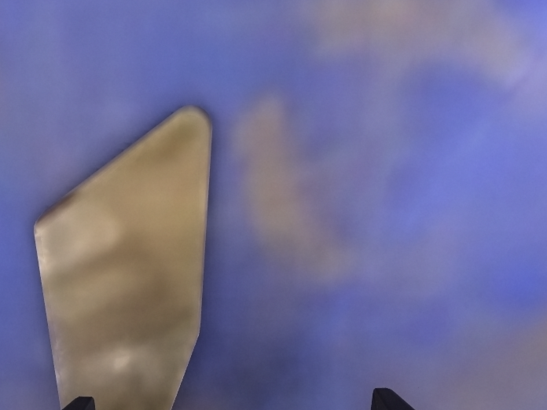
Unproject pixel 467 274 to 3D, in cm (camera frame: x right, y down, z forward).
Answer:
(4.0, 1.5, 12.8)

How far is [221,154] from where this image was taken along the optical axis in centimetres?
11.5

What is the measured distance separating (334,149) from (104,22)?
0.05 meters

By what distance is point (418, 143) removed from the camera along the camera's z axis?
0.12 meters

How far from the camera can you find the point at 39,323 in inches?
5.07

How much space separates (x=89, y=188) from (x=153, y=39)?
0.03m

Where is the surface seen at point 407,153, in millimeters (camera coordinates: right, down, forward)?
(26, -10, 117)

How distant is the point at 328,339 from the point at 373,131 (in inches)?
1.89

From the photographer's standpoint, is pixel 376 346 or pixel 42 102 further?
pixel 376 346

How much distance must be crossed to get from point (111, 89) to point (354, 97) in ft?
0.15

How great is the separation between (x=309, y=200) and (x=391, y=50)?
0.106ft

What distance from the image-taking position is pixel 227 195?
0.12 metres

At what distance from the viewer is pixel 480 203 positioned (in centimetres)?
12.2

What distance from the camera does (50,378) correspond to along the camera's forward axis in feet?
0.44

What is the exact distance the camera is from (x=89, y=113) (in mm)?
111

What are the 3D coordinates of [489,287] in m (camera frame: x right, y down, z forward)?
(0.045, 0.018, 0.130)

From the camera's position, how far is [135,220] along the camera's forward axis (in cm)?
11.4

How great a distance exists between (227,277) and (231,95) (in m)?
0.04

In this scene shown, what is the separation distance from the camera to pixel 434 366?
13.8 centimetres
